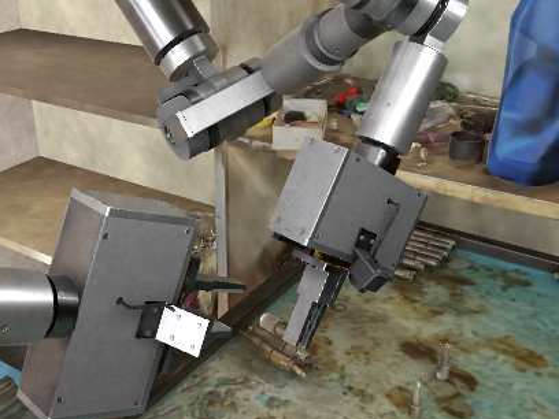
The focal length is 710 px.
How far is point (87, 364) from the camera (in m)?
0.465
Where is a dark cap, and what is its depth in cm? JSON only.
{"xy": [462, 147], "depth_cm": 108.2}
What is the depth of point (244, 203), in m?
1.365
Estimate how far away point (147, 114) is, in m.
1.366
